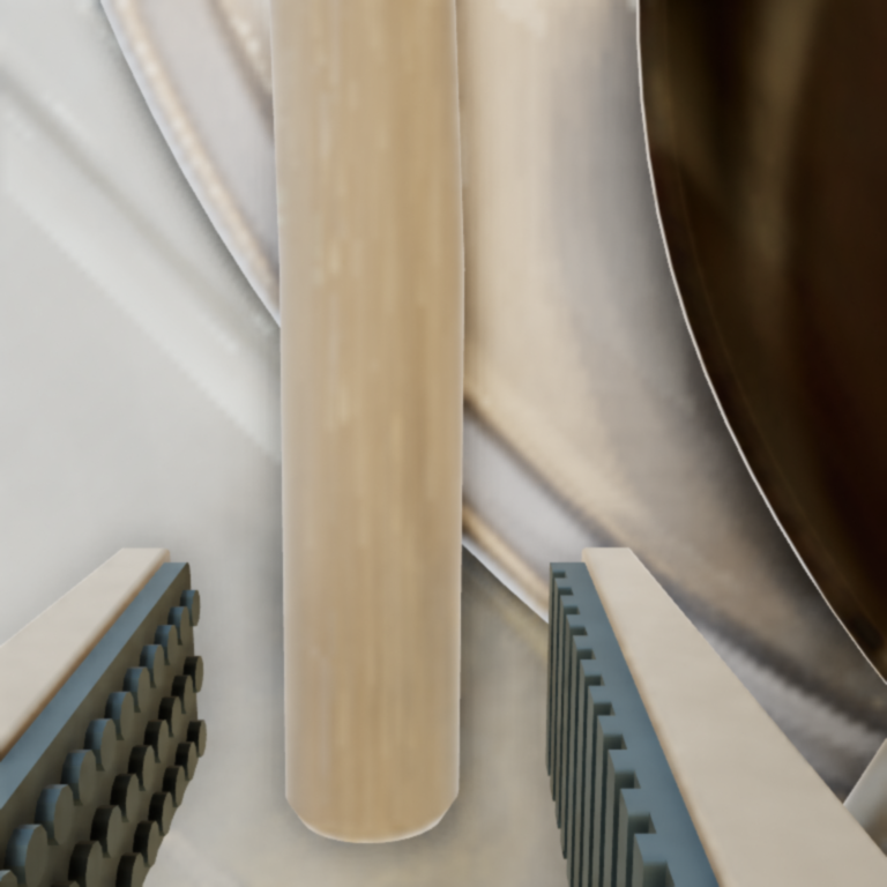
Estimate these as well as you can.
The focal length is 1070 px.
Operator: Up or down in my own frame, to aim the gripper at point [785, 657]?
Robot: down
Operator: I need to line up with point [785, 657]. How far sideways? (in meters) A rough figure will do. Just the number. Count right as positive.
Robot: +0.05
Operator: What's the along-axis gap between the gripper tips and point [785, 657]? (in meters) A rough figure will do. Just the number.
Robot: 0.03
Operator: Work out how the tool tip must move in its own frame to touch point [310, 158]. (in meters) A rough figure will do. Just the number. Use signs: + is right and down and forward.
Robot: (-0.01, -0.04, +0.01)
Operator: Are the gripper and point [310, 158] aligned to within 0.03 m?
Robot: no
